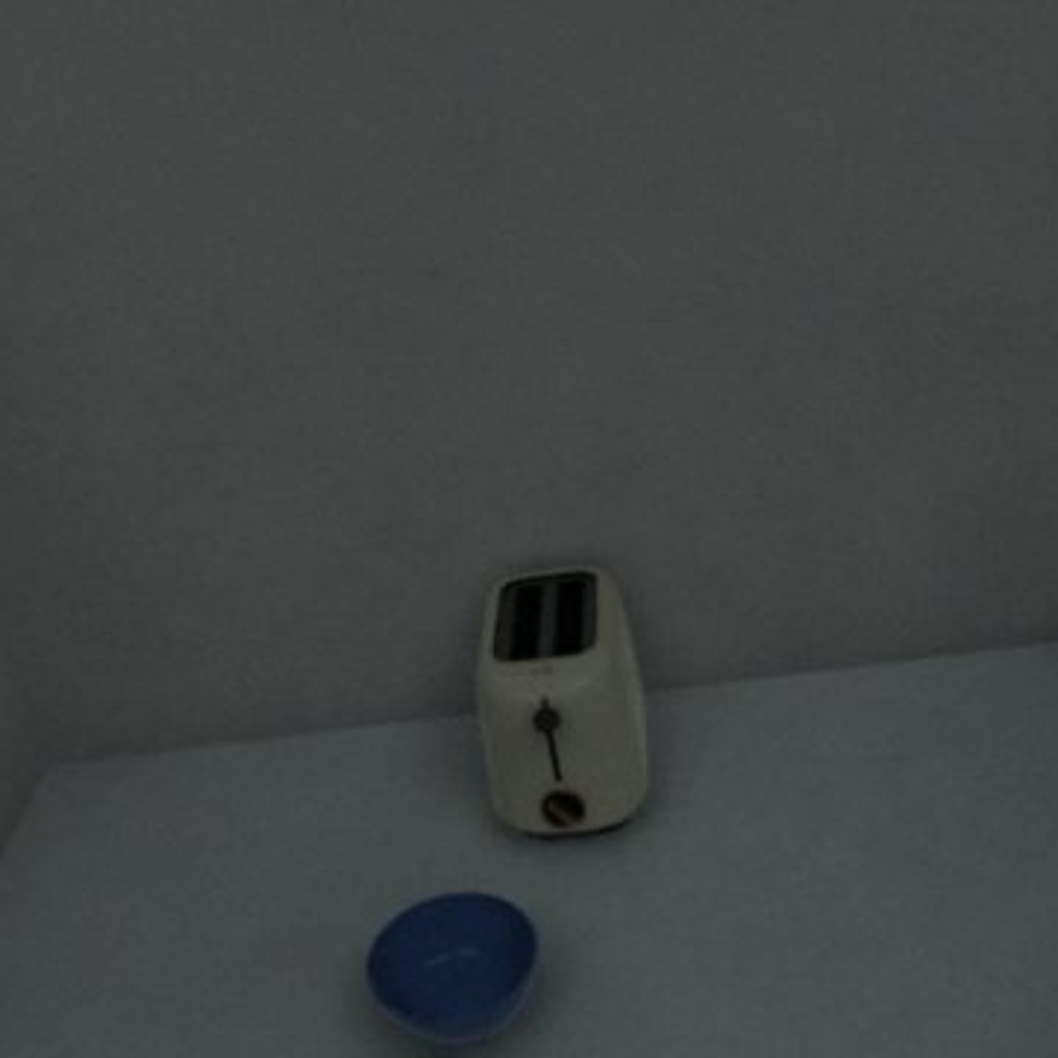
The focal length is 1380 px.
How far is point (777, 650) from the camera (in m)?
1.30
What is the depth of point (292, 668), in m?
1.37
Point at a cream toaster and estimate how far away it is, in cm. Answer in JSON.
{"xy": [536, 697], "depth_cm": 111.6}
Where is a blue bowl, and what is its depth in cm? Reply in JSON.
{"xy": [468, 974], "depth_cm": 105.6}
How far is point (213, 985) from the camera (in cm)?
112.3
